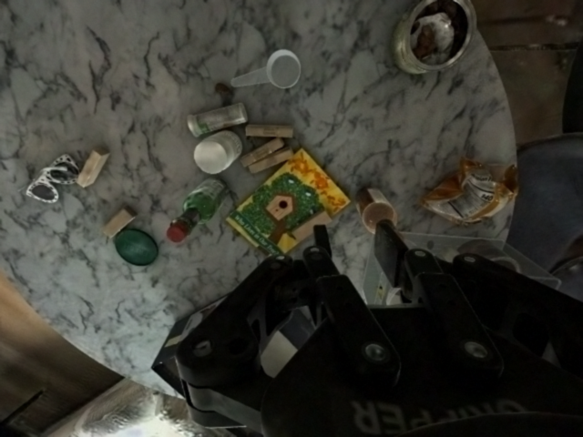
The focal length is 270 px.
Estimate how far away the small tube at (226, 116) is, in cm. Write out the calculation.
Physical span ≈ 7.4 cm
Endpoints: (199, 124), (245, 111)
Apparent span = sqrt((245 - 199)^2 + (124 - 111)^2) = 48 px
Depth = focal length * physical span / apparent span = 270 * 7.4 / 48 = 41.6 cm
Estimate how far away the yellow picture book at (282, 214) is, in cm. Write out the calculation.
Physical span ≈ 19.4 cm
Endpoints: (252, 243), (326, 173)
Apparent span = sqrt((326 - 252)^2 + (243 - 173)^2) = 102 px
Depth = focal length * physical span / apparent span = 270 * 19.4 / 102 = 51.4 cm
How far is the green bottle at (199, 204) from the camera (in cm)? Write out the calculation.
Physical span ≈ 4.6 cm
Endpoints: (188, 195), (213, 215)
Apparent span = sqrt((213 - 188)^2 + (215 - 195)^2) = 32 px
Depth = focal length * physical span / apparent span = 270 * 4.6 / 32 = 38.8 cm
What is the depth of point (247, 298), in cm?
9.7
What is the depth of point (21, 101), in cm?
45.2
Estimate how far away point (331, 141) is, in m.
0.458
